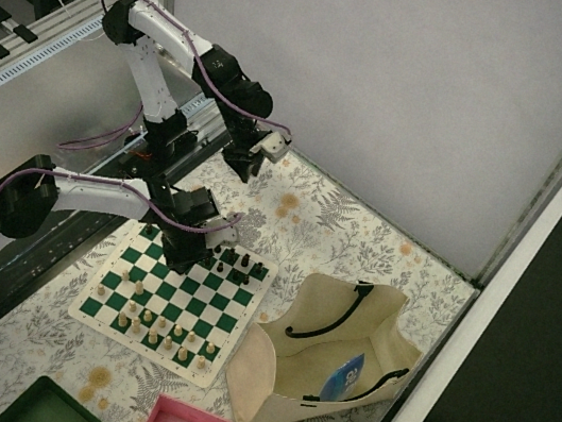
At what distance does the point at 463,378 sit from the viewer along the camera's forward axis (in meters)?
2.449

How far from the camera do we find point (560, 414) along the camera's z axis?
7.970 ft

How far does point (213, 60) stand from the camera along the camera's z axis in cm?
143.7

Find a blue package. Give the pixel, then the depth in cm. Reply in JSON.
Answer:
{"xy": [337, 389], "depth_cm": 143.9}

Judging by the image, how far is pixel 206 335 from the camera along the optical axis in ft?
5.131

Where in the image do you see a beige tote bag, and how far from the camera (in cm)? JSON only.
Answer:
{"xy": [271, 351], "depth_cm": 129.6}

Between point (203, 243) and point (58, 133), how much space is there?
21.49 inches

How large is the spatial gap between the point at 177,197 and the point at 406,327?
60.0 cm

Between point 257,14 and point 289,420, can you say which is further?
point 257,14

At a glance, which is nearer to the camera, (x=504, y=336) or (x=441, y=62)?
(x=441, y=62)

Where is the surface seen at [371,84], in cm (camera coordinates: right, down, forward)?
(20.3, -28.5, 165.9)

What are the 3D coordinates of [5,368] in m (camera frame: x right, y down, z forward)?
(-0.537, 0.307, 1.461)

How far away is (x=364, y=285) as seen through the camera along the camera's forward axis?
1395 millimetres

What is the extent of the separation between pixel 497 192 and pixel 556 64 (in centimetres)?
35.7

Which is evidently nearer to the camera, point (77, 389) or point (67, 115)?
point (77, 389)

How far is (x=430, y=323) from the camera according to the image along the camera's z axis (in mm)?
1667

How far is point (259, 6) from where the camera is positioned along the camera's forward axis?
1.749 meters

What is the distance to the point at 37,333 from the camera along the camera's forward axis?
4.961 ft

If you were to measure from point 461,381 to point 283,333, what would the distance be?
1169 mm
